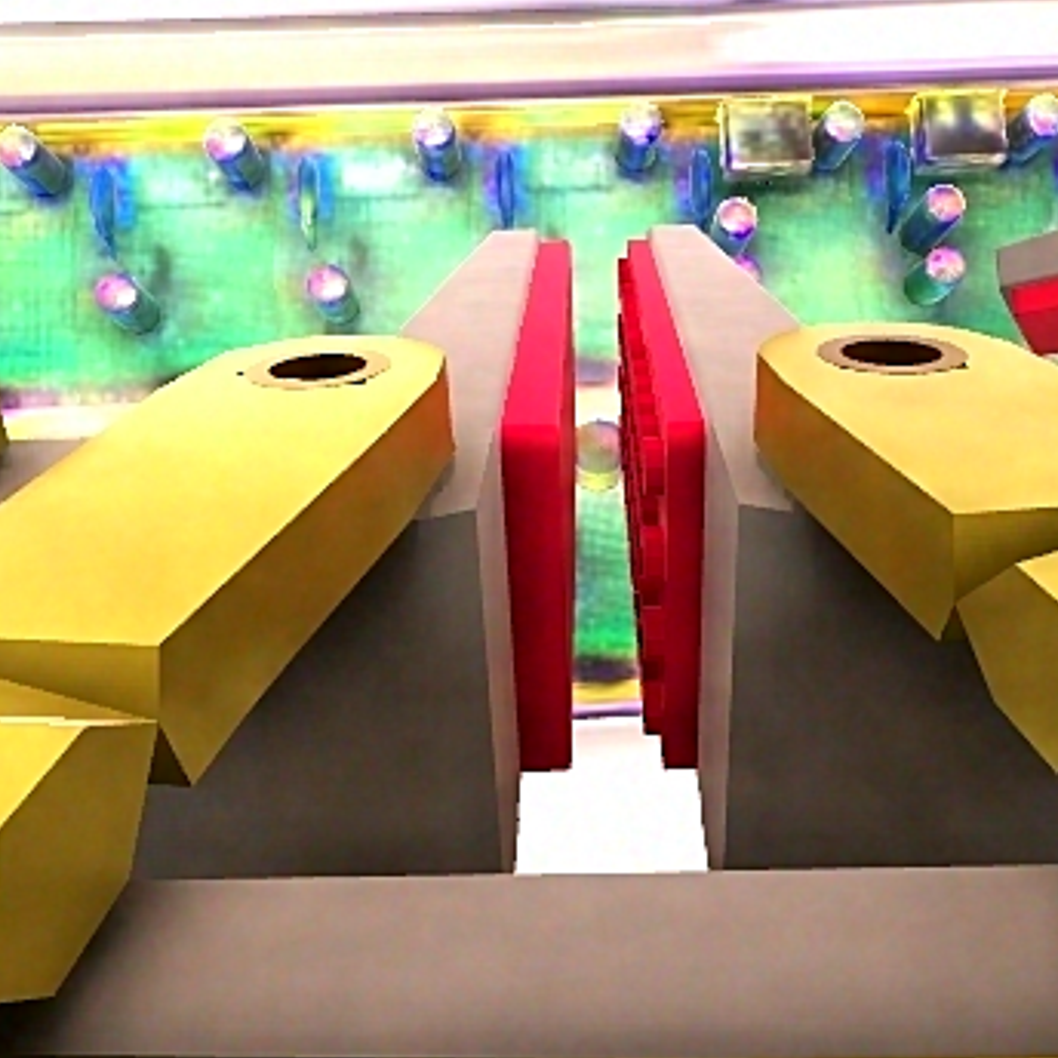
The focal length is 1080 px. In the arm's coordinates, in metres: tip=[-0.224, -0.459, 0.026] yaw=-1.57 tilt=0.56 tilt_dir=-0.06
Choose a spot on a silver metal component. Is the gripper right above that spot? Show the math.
Silver metal component: at (782, 121)
Spot straight below the gripper: (580, 469)
Gap right in the image ≈ 0.032 m
Gap up in the image ≈ 0.051 m
Image right, in the arm's axes = (cos(yaw), sin(yaw)) = (cos(-1.57), sin(-1.57)) = (0.001, -1.000)
Image up, in the arm's axes = (-sin(yaw), cos(yaw)) = (1.000, 0.001)
Move = gap right * image right + gap up * image up = 0.032 * (0.001, -1.000) + 0.051 * (1.000, 0.001) = (0.051, -0.032) m
Target = tip + move = (-0.224, -0.459) + (0.051, -0.032) = (-0.173, -0.491) m
Length of the move = sqrt(0.051^2 + (-0.032)^2) = 0.060 m
Lined up (within 0.02 m)? 0.060 >= 0.02, so no
